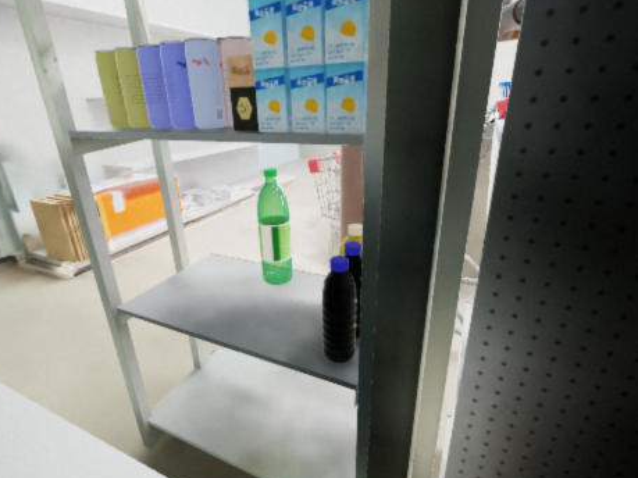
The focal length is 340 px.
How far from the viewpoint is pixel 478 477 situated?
54.4cm

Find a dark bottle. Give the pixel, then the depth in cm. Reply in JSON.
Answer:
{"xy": [335, 284], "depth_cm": 57.8}

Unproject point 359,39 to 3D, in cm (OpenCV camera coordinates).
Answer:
(4.7, -24.1, 41.4)

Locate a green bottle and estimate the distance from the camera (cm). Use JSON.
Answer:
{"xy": [275, 206], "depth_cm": 82.7}

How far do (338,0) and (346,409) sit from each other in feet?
3.170

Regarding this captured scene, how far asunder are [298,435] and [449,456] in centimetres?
47.9

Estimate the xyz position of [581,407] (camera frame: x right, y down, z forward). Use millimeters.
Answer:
(327, 211, 440)

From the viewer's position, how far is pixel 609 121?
1.088 ft

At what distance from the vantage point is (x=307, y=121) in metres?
0.480

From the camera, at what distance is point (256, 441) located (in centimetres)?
89.8

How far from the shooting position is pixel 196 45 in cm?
55.4

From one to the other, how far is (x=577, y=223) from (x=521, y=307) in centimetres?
11.8

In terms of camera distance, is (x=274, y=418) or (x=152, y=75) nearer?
(x=152, y=75)

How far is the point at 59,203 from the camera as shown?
1.879m

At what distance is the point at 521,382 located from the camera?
460mm

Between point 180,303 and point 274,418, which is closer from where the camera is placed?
point 180,303

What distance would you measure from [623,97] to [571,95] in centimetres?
4.0

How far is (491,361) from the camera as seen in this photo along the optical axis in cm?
46.8
